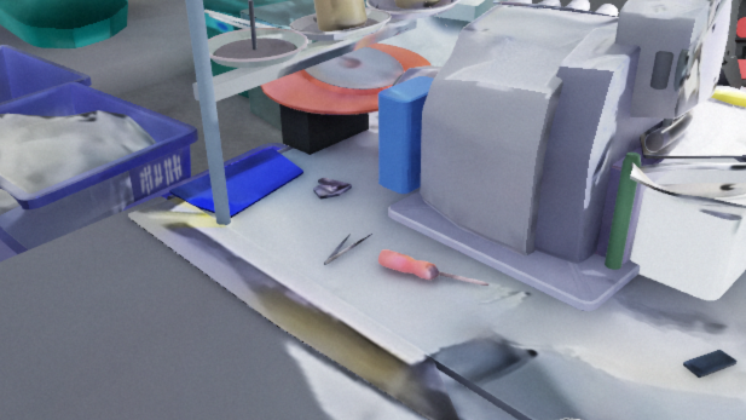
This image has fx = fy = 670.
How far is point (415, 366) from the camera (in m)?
0.587
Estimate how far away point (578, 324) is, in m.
0.622
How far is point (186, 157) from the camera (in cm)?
194.7
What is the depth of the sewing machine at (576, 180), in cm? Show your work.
Real size ~ 32.4 cm
Opposite edges: (562, 7), (588, 310)
Size in the image = sqrt((588 - 562)**2 + (310 - 7)**2) = 304 px
Depth = focal length * real size / size in the image = 670 * 32.4 / 304 = 71.4 cm
